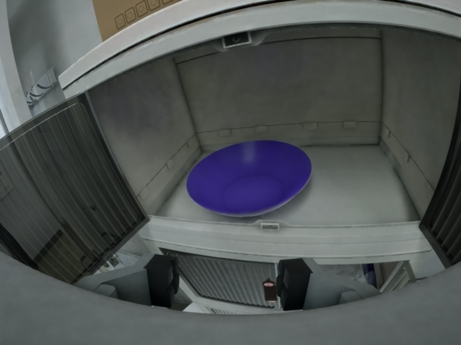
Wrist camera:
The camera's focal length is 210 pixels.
Which of the point at (143, 101) or the plate located at (245, 189) is nearest the gripper's fingertips?
A. the plate located at (245, 189)
B. the point at (143, 101)
Answer:
A
Robot, how far forward along the gripper's pointing direction is the point at (305, 77) from your fingertips?
A. 175 millimetres
B. 63 millimetres
C. 291 millimetres
D. 105 millimetres
Answer:
C
is the point at (317, 96) left of the jaws
A. Yes
B. No
Answer:
B
What left-right and up-down translation of the end effector aligns it with the point at (305, 77), leaving depth alone?
A. left 152 millimetres, down 225 millimetres
B. left 152 millimetres, up 225 millimetres
C. right 152 millimetres, down 225 millimetres
D. right 152 millimetres, up 225 millimetres
Answer:
D
what's the forward distance to the point at (317, 96) from the fingertips along the gripper's pointing direction
A. 169 millimetres
B. 304 millimetres
Answer:
B
